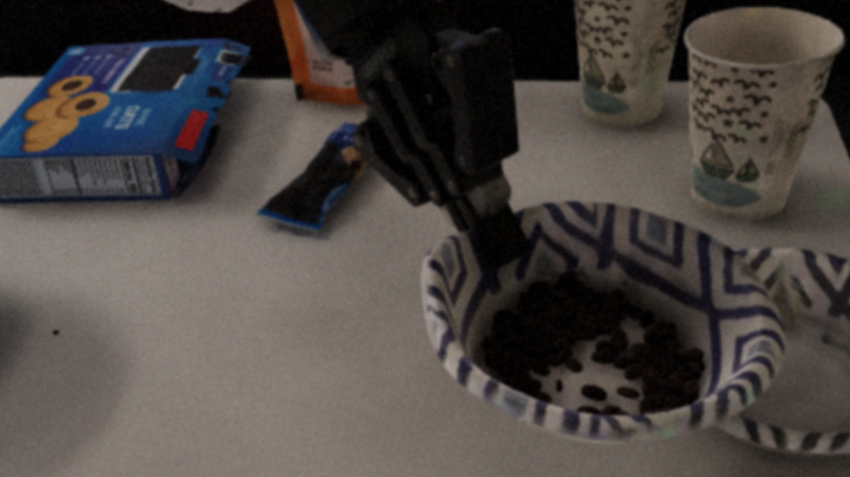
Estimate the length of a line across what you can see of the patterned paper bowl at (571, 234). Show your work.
True size ≈ 14.3 cm
Edges: (426, 322), (782, 322)
Size in the image = 782 - 426 = 356 px
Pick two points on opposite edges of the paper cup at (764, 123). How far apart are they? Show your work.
True size ≈ 13.3 cm
Edges: (764, 7), (764, 217)
Size in the image = 217 - 7 = 210 px
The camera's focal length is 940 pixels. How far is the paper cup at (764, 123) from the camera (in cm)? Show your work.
Distance = focal length · true size / size in the image = 940 · 13.3 / 210 = 59.5 cm
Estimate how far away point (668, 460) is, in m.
0.455
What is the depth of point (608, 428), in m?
0.340
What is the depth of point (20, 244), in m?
0.668
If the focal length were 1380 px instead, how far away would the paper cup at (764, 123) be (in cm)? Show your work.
Distance = focal length · true size / size in the image = 1380 · 13.3 / 210 = 87.4 cm
